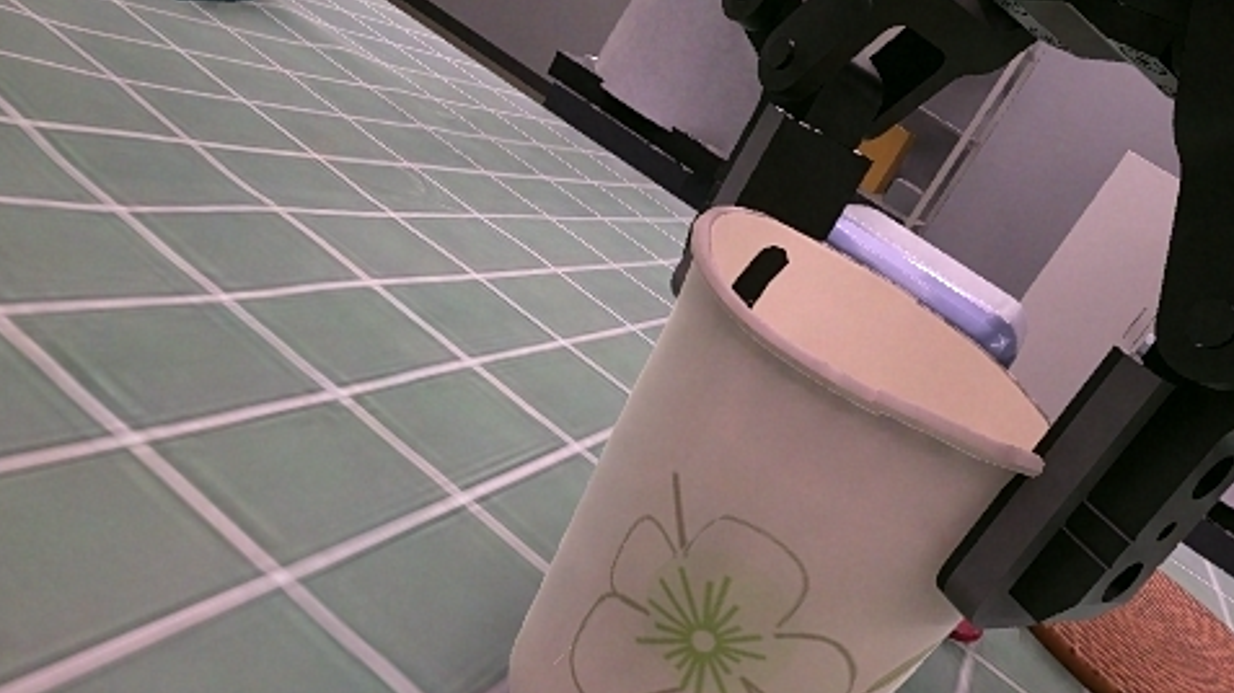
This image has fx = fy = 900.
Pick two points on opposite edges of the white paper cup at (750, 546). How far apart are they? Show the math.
Real size: about 5.7 cm
Edges: (592, 471), (941, 638)
Size in pixels = sqrt((941 - 592)^2 + (638 - 471)^2) = 387 px
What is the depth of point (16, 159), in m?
0.215
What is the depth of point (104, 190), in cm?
22.5
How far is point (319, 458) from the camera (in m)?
0.181
